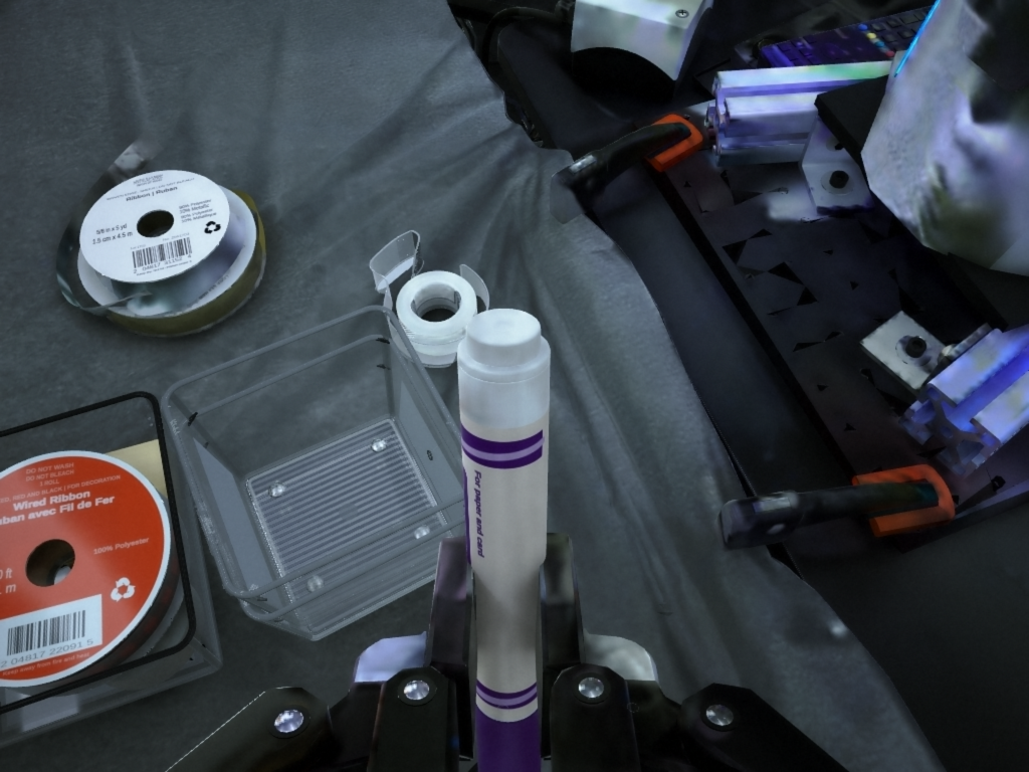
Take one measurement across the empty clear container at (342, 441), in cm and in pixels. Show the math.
Real span ≈ 10.2 cm
Edge pixels: (195, 508), (446, 408)
Span in the image = √((446 − 195)² + (508 − 408)²) = 270 px
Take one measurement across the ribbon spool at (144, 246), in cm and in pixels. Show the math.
Real span ≈ 9.8 cm
Edge pixels: (91, 313), (202, 176)
Span in the image = √((202 − 91)² + (313 − 176)²) = 176 px
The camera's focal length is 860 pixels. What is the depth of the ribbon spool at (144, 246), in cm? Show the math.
Distance = focal length × real span ÷ span in the image = 860 × 9.8 ÷ 176 = 47.9 cm
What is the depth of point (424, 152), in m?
0.555
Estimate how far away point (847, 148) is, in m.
0.473
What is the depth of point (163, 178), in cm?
48.9
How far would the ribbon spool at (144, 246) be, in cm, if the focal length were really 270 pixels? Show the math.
Distance = focal length × real span ÷ span in the image = 270 × 9.8 ÷ 176 = 15.0 cm
